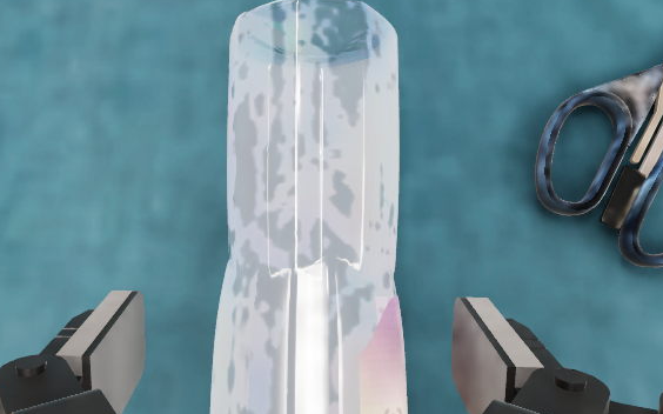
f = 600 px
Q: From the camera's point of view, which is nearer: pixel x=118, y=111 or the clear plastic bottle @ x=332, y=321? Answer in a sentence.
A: The closer one is the clear plastic bottle @ x=332, y=321.
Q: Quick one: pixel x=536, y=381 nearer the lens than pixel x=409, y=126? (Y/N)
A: Y
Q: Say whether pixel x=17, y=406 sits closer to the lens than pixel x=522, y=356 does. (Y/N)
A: Y
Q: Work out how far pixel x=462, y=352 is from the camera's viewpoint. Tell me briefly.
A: About 144 mm from the camera.
